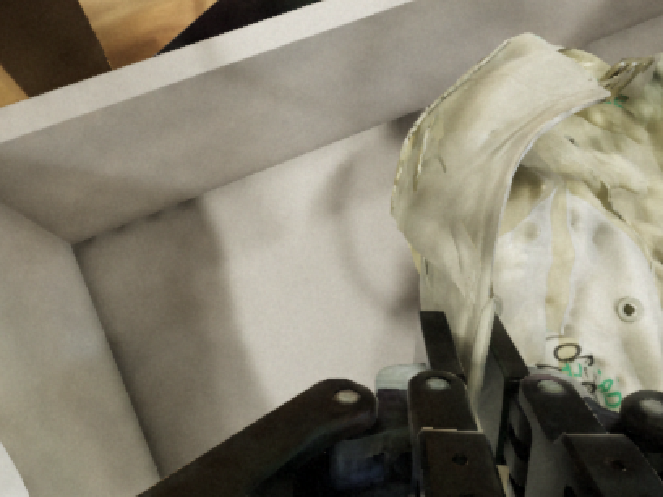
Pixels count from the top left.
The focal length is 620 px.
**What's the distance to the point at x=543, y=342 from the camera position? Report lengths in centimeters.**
20 cm

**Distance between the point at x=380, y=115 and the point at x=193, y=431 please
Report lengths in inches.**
7 in

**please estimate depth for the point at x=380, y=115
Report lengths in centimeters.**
32 cm

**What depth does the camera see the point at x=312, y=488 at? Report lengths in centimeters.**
13 cm

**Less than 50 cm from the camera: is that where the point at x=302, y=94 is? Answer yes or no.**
Yes

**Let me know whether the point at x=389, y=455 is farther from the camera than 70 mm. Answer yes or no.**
Yes

